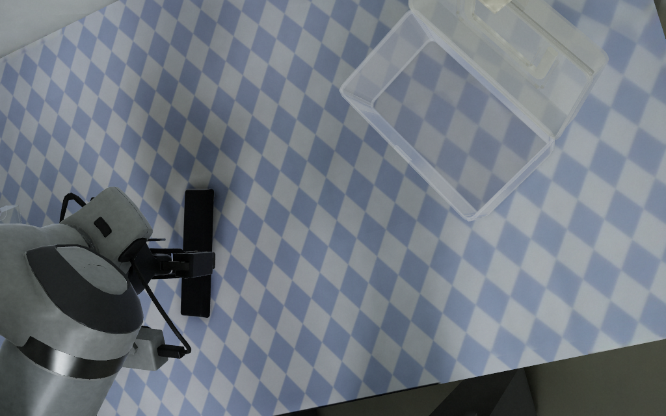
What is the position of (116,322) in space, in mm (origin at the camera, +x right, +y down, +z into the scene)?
(-173, 91, 521)

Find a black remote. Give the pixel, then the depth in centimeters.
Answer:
[195, 241], 84.5 centimeters

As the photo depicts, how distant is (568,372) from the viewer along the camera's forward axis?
1362 millimetres

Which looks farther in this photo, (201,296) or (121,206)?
(201,296)

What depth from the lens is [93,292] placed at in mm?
516

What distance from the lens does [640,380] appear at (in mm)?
1310

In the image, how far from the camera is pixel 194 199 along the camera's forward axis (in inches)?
33.41

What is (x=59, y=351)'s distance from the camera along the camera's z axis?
505 millimetres

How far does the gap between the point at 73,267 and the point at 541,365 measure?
1113 mm

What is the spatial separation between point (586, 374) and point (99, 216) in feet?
3.579

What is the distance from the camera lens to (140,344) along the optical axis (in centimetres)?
64.1

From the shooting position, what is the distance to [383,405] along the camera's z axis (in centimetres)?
150.9

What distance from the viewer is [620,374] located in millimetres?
1325

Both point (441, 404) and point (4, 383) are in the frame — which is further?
point (441, 404)

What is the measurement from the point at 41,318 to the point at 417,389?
1113 mm

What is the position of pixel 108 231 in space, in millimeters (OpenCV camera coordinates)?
(-215, 22, 626)

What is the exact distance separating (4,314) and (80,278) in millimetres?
61
